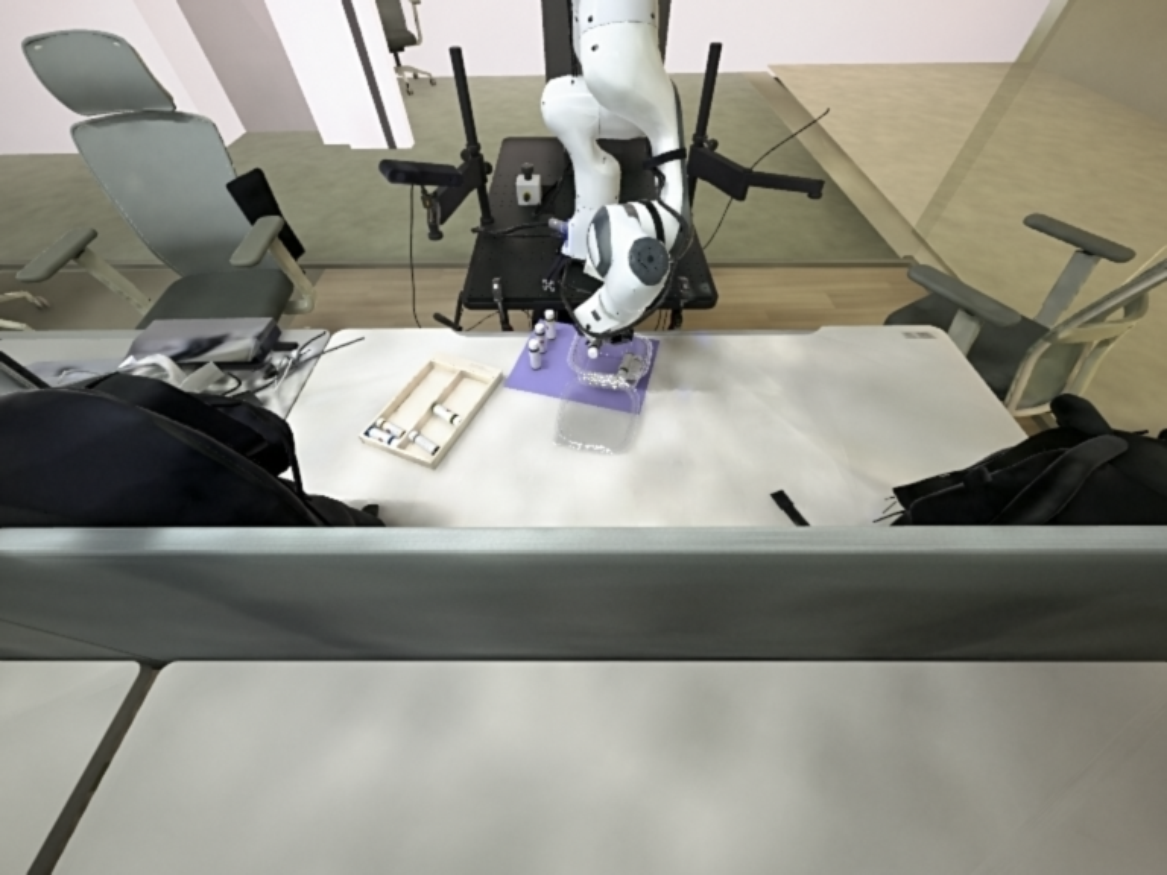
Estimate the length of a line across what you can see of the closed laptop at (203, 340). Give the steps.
True size ~ 31.1 cm
Edges: (132, 342), (264, 339)
Apparent size = sqrt((264 - 132)**2 + (342 - 339)**2) = 132 px
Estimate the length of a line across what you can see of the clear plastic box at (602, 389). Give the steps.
True size ~ 16.3 cm
Edges: (567, 382), (639, 398)
Apparent size = sqrt((639 - 567)**2 + (398 - 382)**2) = 74 px
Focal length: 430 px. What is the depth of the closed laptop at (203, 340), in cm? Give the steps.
Depth = focal length * true size / apparent size = 430 * 31.1 / 132 = 101.3 cm
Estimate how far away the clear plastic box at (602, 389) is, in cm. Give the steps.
Depth = focal length * true size / apparent size = 430 * 16.3 / 74 = 94.7 cm
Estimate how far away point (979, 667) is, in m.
0.649
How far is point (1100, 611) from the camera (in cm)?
46.6
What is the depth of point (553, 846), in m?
0.533
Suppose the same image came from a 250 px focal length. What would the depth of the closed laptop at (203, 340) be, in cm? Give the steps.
Depth = focal length * true size / apparent size = 250 * 31.1 / 132 = 58.9 cm
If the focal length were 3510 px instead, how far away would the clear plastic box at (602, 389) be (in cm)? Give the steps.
Depth = focal length * true size / apparent size = 3510 * 16.3 / 74 = 773.1 cm
